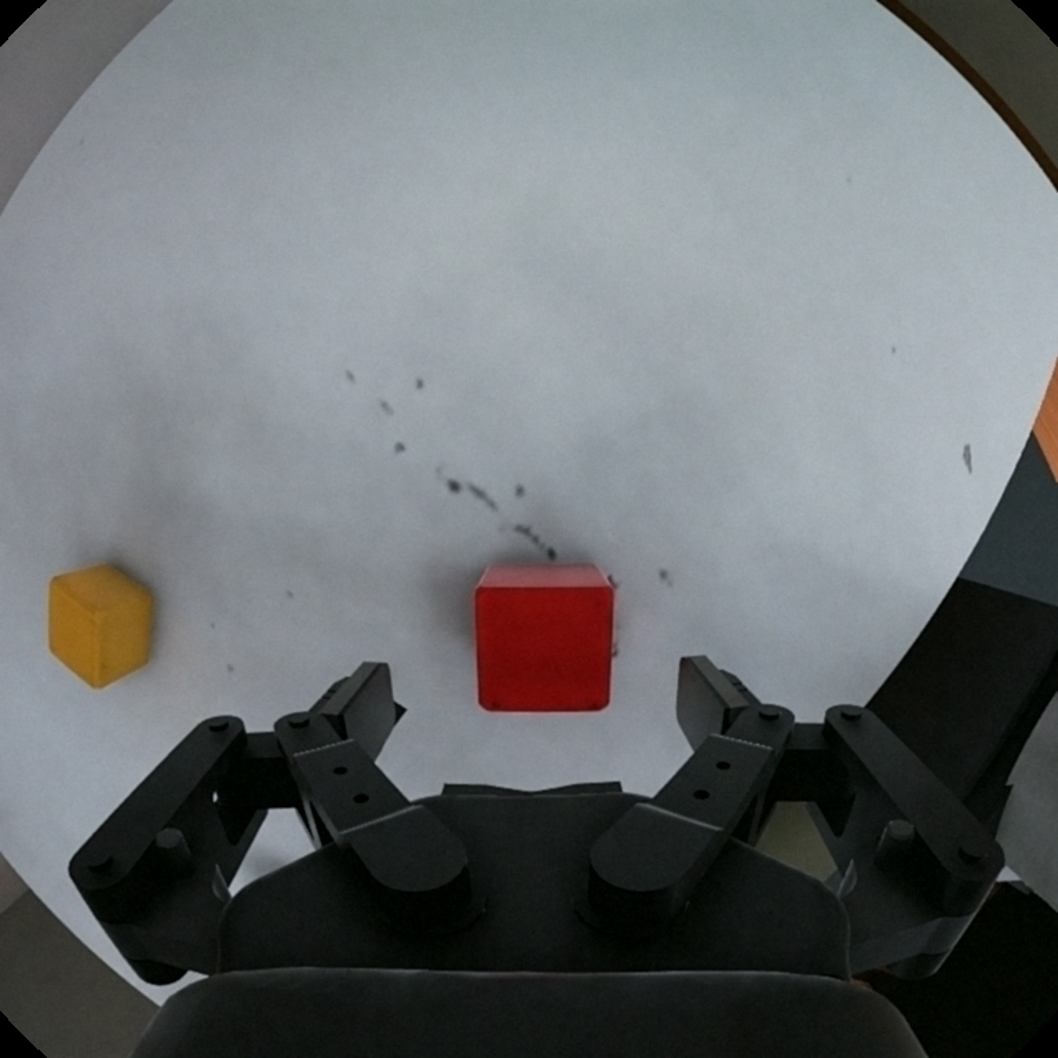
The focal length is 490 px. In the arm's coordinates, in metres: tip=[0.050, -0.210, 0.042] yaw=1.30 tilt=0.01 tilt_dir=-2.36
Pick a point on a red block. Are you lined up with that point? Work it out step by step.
Red block: at (540, 609)
Going straight down, the gripper lands at: (535, 657)
Error right in the image ~ 0.002 m
Error up in the image ~ 0.017 m
Image right, in the arm's axes = (cos(yaw), sin(yaw)) = (cos(1.30), sin(1.30)) = (0.267, 0.964)
Image up, in the arm's axes = (-sin(yaw), cos(yaw)) = (-0.964, 0.267)
Move = error right * image right + error up * image up = 0.002 * (0.267, 0.964) + 0.017 * (-0.964, 0.267) = (-0.016, 0.006) m
Target = tip + move = (0.050, -0.210) + (-0.016, 0.006) = (0.034, -0.204) m
Distance to move = sqrt((-0.016)**2 + 0.006**2) = 0.017 m
Lined up (within 0.02 m)? 0.017 < 0.02, so yes
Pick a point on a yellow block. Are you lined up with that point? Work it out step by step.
Yellow block: at (98, 613)
Going straight down, the gripper lands at: (535, 657)
Error right in the image ~ -0.212 m
Error up in the image ~ 0.006 m
Image right, in the arm's axes = (cos(yaw), sin(yaw)) = (cos(1.30), sin(1.30)) = (0.267, 0.964)
Image up, in the arm's axes = (-sin(yaw), cos(yaw)) = (-0.964, 0.267)
Move = error right * image right + error up * image up = -0.212 * (0.267, 0.964) + 0.006 * (-0.964, 0.267) = (-0.062, -0.203) m
Target = tip + move = (0.050, -0.210) + (-0.062, -0.203) = (-0.012, -0.413) m
Distance to move = sqrt((-0.062)**2 + (-0.203)**2) = 0.212 m
Lined up (within 0.02 m)? 0.212 >= 0.02, so no
